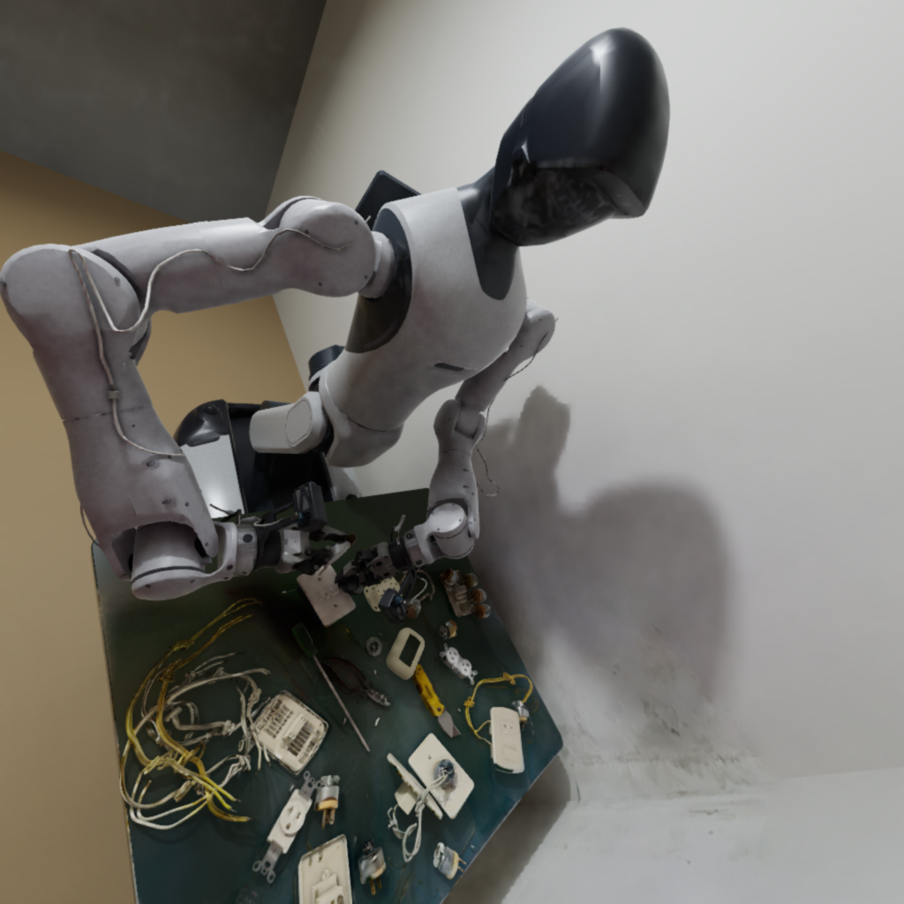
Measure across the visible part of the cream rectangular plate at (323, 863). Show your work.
Real size ≈ 7.5 cm
Edge pixels: (298, 873), (348, 868)
Apparent size = sqrt((348 - 298)^2 + (873 - 868)^2) = 50 px
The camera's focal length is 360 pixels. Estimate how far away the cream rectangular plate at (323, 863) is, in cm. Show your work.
Distance from the camera = focal length * real size / apparent size = 360 * 7.5 / 50 = 54.0 cm
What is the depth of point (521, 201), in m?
0.494
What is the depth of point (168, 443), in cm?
44.8
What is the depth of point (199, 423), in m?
1.207
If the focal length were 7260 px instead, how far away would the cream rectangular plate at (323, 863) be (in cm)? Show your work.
Distance from the camera = focal length * real size / apparent size = 7260 * 7.5 / 50 = 1089.0 cm
